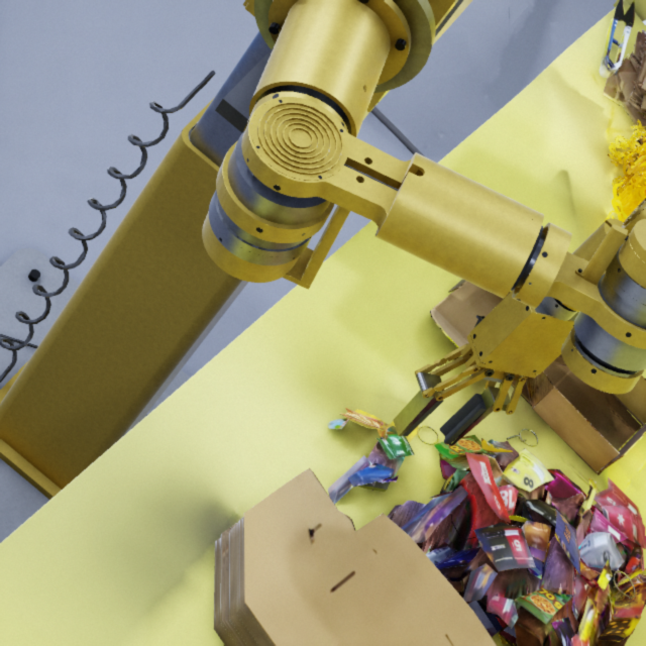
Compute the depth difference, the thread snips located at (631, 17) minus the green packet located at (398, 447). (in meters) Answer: approx. 0.54 m
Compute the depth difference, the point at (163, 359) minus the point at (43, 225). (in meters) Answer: approx. -0.55 m
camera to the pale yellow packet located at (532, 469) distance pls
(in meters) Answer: approx. 2.53 m
